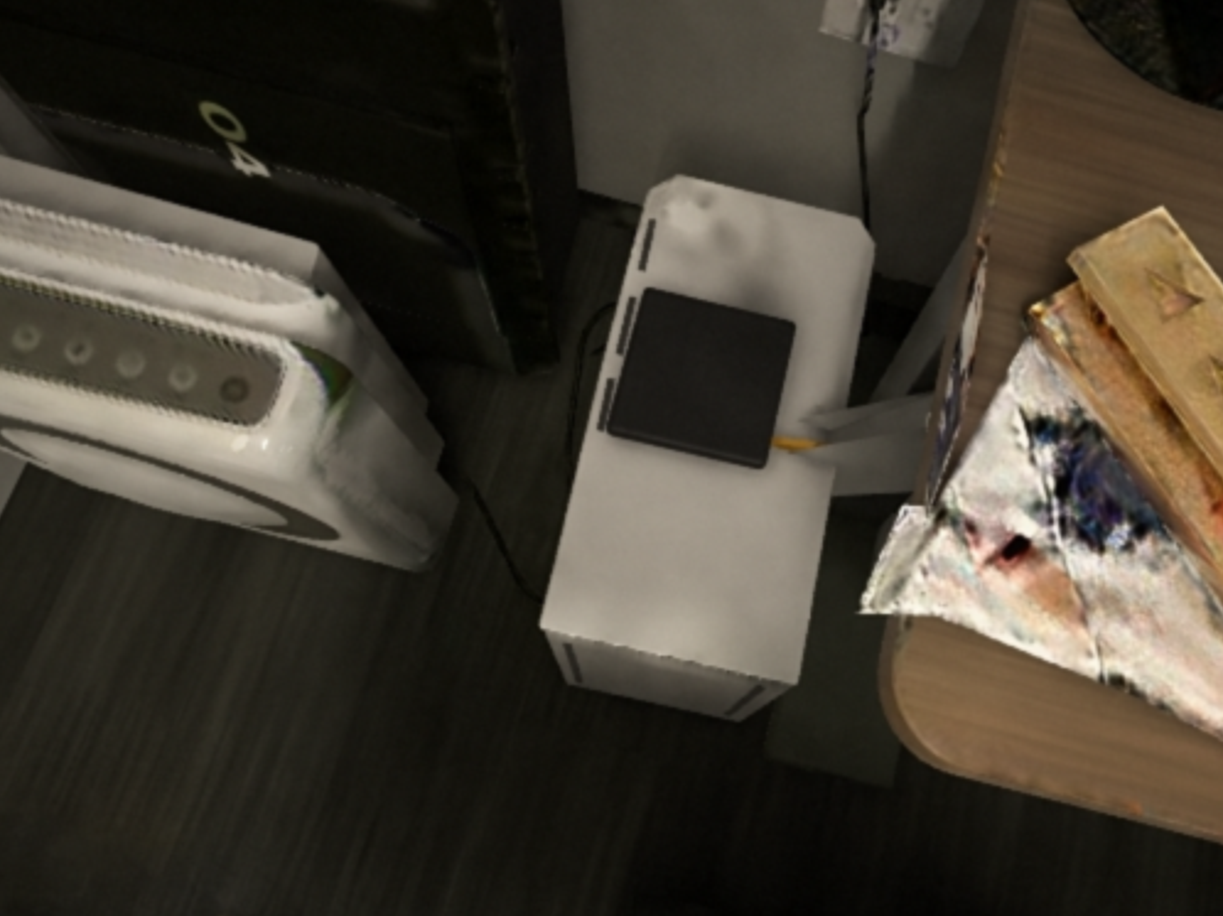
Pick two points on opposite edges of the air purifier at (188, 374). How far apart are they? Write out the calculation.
True size: about 26.7 cm
Opposite edges: (152, 505), (232, 218)
Size in pixels = sqrt((232 - 152)^2 + (505 - 218)^2) = 298 px
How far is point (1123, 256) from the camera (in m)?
0.440
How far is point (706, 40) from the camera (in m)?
0.979
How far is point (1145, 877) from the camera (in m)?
1.174
